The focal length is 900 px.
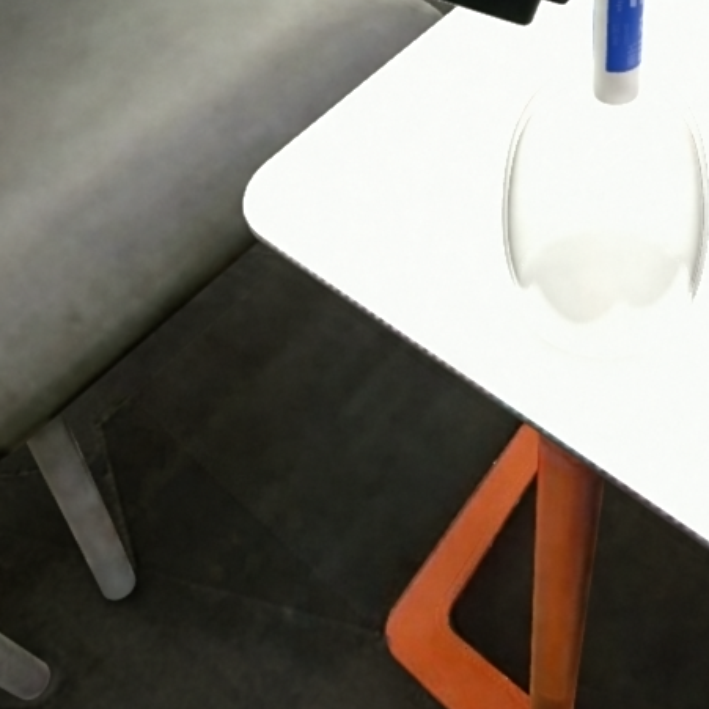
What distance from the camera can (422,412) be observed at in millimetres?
1128

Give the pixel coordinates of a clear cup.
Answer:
(579, 168)

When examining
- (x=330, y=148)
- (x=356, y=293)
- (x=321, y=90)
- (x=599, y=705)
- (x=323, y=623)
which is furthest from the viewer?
(x=323, y=623)

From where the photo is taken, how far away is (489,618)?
980 mm

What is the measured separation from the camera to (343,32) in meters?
0.885

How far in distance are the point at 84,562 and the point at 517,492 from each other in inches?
19.53

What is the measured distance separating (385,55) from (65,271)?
37.3 centimetres

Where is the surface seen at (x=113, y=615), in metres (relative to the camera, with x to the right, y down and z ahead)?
(-0.254, 0.270, 1.067)

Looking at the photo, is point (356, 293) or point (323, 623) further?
point (323, 623)

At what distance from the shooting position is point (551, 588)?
1.838ft

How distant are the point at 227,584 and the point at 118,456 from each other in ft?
0.752

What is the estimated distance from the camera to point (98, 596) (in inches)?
42.61

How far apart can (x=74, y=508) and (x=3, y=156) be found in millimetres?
351

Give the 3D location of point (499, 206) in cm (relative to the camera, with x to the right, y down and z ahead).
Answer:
(7.5, -7.7, 45.4)

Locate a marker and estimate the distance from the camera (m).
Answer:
(609,40), 0.292 m

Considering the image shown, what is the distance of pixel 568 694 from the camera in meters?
0.710

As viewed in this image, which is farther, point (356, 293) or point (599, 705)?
point (599, 705)

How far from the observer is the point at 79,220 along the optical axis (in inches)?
31.03

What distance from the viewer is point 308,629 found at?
1014 mm
